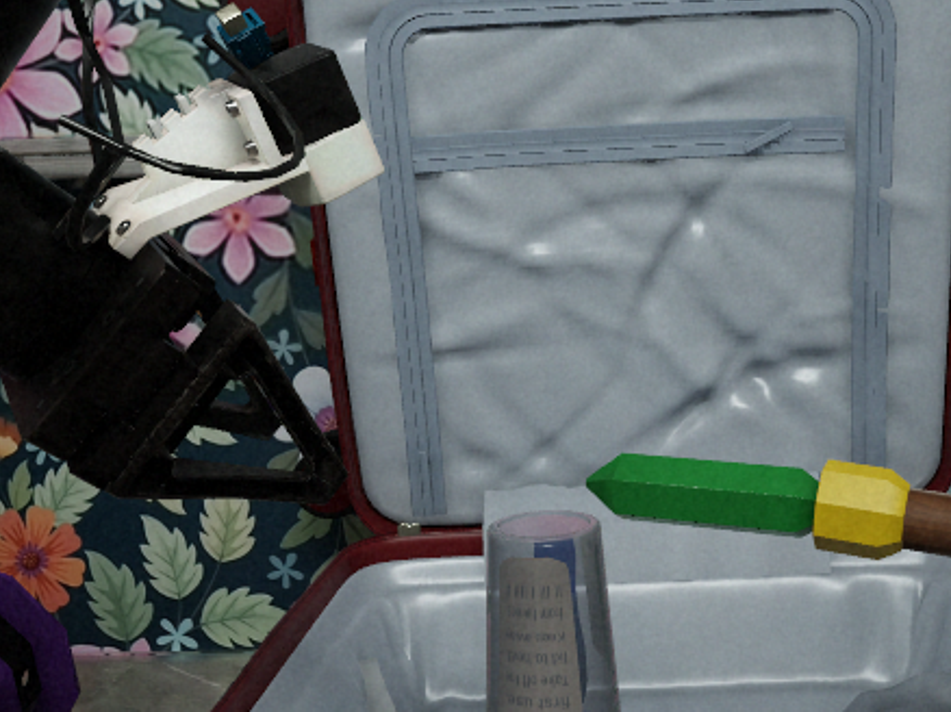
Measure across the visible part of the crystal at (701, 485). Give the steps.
Actual span ≈ 2.9 cm
Edge pixels: (698, 526), (704, 460)
Apparent span = √((704 − 698)² + (526 − 460)²) = 66 px
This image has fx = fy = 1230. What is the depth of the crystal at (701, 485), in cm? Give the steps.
Distance from the camera = focal length × actual span ÷ apparent span = 1230 × 2.9 ÷ 66 = 54.0 cm
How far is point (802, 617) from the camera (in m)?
0.808
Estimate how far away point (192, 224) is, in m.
0.960
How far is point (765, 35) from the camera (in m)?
0.762
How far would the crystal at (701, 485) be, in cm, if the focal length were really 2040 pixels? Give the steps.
Distance from the camera = focal length × actual span ÷ apparent span = 2040 × 2.9 ÷ 66 = 89.6 cm
